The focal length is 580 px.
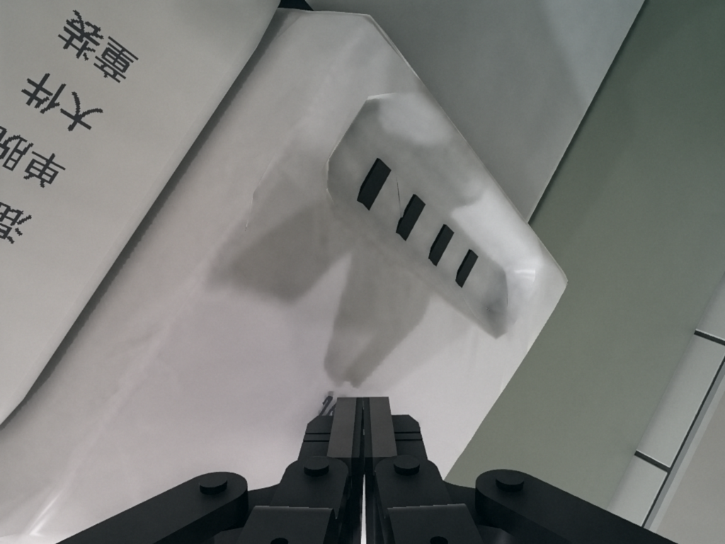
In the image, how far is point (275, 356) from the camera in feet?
0.448

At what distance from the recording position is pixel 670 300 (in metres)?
0.511

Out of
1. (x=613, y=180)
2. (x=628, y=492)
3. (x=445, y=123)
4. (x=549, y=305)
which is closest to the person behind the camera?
(x=445, y=123)

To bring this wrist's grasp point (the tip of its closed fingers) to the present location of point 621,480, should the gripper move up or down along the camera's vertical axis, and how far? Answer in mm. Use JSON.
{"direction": "down", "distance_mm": 181}

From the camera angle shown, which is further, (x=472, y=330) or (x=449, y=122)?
(x=472, y=330)

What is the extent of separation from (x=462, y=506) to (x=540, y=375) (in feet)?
0.912

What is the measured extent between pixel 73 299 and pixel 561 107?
19.4 cm

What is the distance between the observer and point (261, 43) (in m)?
0.132

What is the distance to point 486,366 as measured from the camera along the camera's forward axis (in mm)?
213

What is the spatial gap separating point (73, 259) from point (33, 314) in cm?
1.4

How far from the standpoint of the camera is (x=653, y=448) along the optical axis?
2.044ft

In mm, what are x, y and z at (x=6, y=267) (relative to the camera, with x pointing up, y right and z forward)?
(1, -68, 111)

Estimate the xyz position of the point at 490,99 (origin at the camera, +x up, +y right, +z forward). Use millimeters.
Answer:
(58, 43, 198)

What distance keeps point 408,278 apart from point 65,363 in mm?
85

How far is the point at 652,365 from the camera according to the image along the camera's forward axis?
54.3cm

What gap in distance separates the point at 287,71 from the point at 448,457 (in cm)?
16.1

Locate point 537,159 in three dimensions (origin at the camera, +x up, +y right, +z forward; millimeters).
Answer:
(45, 70, 234)

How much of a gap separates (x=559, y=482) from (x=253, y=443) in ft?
1.241

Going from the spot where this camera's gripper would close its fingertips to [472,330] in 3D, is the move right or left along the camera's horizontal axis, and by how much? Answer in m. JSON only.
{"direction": "right", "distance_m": 0.036}

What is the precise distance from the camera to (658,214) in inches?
16.06

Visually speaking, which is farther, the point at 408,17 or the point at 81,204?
the point at 408,17

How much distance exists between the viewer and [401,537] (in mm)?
81

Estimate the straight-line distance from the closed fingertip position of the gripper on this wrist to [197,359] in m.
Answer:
0.051

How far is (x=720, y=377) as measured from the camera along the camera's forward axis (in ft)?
2.012

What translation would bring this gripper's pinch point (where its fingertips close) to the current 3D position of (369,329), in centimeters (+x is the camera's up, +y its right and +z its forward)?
(2.8, 0.1, 0.7)

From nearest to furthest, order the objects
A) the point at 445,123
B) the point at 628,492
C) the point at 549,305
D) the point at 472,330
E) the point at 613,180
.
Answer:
the point at 445,123, the point at 472,330, the point at 549,305, the point at 613,180, the point at 628,492

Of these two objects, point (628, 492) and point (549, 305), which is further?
point (628, 492)
